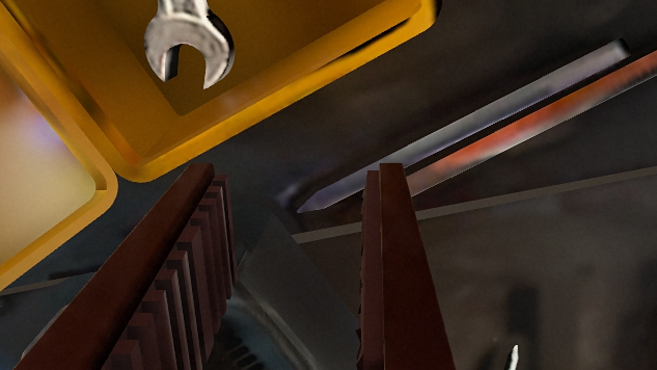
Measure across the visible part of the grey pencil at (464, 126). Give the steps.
True size ≈ 12.5 cm
Opposite edges: (297, 210), (627, 45)
Size in pixels = √((627 - 297)² + (210 - 45)²) = 369 px
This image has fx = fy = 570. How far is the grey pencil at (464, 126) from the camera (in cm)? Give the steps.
Depth = focal length · true size / size in pixels = 570 · 12.5 / 369 = 19.3 cm
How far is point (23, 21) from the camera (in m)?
0.152
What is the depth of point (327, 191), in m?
0.204
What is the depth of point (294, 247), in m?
0.207
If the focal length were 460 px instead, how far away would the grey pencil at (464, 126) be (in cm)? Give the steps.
Depth = focal length · true size / size in pixels = 460 · 12.5 / 369 = 15.6 cm
